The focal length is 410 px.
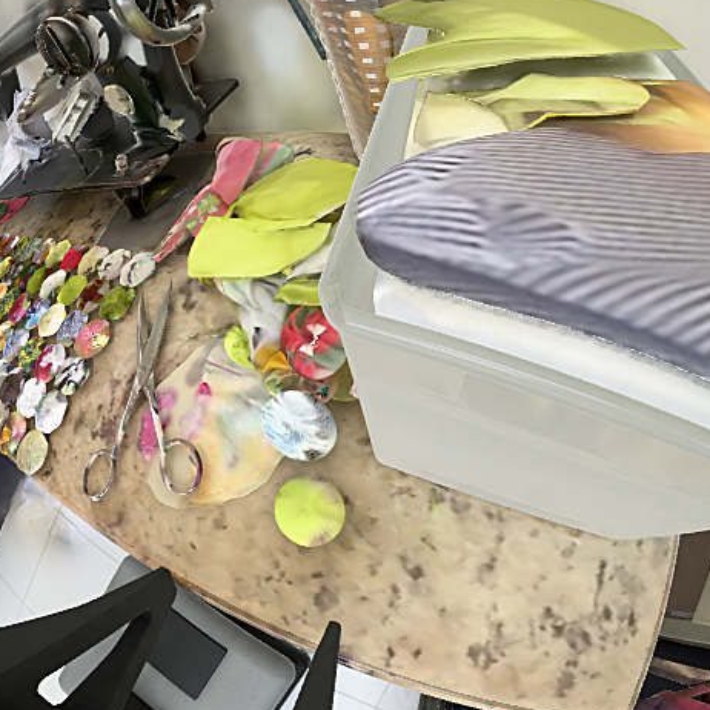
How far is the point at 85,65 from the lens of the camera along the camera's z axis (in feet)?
0.725

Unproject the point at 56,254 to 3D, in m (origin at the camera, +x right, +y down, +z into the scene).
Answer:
(-0.308, -0.110, 0.341)

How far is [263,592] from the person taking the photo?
186mm

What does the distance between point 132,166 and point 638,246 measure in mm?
360

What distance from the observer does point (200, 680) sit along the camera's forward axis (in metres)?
0.595

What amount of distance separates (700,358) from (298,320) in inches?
6.92

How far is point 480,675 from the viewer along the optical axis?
0.507 ft

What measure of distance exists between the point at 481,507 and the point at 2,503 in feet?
5.116

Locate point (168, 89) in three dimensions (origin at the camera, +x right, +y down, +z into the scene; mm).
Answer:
(-153, -232, 277)

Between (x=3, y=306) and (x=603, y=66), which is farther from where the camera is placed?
(x=3, y=306)

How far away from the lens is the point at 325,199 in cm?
24.5

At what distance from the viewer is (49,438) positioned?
244mm

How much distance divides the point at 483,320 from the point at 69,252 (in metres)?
0.414

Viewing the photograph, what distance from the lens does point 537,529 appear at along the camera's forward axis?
0.615 feet

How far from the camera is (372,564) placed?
18.9cm

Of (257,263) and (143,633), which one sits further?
(257,263)

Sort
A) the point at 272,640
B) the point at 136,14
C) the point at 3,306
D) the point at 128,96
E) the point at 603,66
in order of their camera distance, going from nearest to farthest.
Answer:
the point at 603,66 → the point at 136,14 → the point at 128,96 → the point at 3,306 → the point at 272,640
